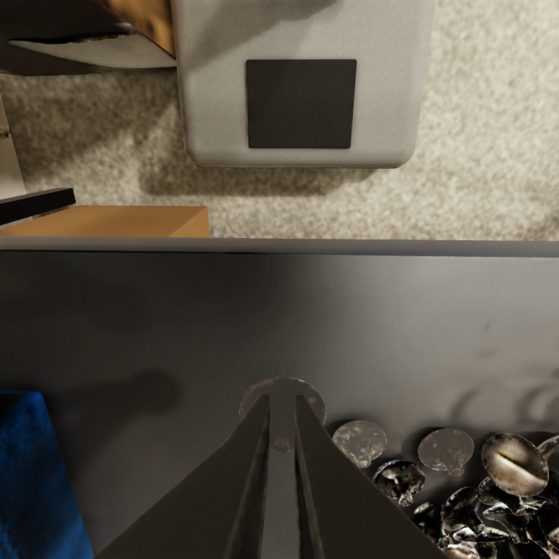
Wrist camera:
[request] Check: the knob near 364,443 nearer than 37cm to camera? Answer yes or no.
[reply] yes
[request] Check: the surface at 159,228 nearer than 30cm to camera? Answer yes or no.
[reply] no
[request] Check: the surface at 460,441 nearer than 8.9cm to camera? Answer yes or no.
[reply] no
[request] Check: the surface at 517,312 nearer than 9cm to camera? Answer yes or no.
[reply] no
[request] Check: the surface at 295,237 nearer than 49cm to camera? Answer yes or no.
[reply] no
